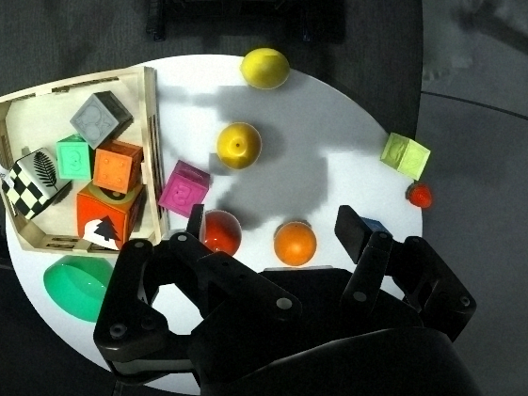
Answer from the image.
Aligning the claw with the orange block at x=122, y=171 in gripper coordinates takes 168 mm left and 23 mm down.
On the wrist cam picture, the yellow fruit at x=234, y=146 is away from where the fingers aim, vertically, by 7 mm up.
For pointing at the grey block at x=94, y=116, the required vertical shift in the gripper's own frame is up.
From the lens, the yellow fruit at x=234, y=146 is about 318 mm away.
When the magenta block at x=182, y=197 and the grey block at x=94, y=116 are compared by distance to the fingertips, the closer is the magenta block.
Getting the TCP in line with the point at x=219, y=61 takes 38 mm left and 116 mm up.
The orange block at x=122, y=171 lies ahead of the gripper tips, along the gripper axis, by 160 mm.
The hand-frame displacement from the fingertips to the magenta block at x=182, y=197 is 90 mm left, 62 mm down and 164 mm forward.
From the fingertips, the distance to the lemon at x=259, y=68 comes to 191 mm.
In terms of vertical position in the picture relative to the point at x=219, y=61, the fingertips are further down.
